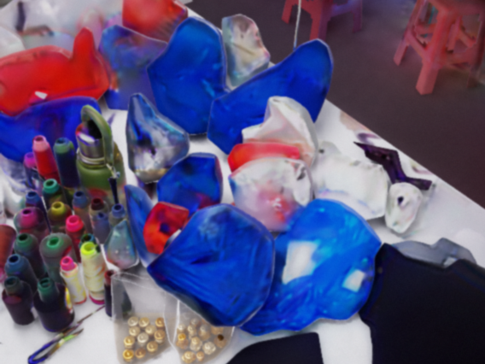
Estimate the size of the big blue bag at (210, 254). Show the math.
Actual size ~ 31.3 cm
Endpoints: (158, 181), (253, 315)
Size in pixels = sqrt((253 - 158)**2 + (315 - 181)**2) = 164 px
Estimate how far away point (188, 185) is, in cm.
107.4
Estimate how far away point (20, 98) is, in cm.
127.0
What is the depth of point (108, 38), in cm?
151.1
